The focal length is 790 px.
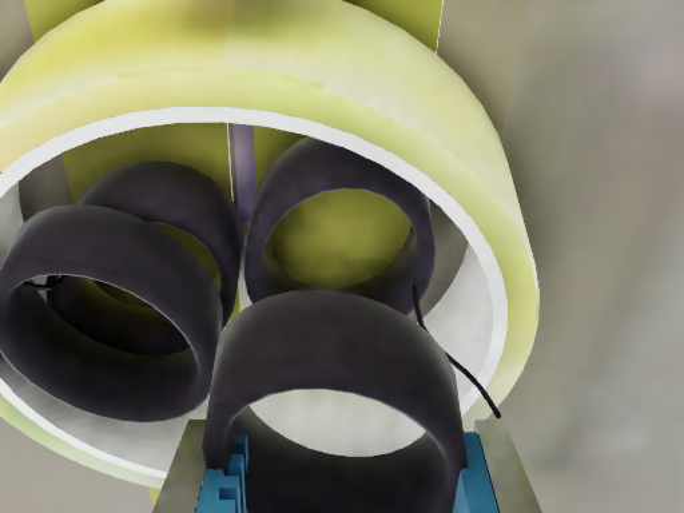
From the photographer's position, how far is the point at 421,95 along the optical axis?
0.097 meters

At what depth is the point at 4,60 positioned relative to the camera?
111 millimetres

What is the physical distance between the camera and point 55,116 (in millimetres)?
89

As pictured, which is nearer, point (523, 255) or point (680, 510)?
point (523, 255)

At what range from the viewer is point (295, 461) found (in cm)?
10.5

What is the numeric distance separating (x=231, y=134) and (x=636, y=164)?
2.47 inches

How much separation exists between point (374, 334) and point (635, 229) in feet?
0.219

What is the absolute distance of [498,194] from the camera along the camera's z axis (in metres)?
0.097

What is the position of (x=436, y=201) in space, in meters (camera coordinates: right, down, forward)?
(0.012, -0.007, 0.097)

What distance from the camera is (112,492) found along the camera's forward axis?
18.7cm

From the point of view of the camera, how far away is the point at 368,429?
14.0 centimetres

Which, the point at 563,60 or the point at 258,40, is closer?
the point at 258,40

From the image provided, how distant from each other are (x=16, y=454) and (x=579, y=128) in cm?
13.8

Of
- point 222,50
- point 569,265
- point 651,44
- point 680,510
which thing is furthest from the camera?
point 680,510

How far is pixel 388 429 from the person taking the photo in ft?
0.450

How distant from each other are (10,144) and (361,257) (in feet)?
0.205

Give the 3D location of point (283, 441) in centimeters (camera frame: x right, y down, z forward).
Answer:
(-0.8, 2.5, 10.5)
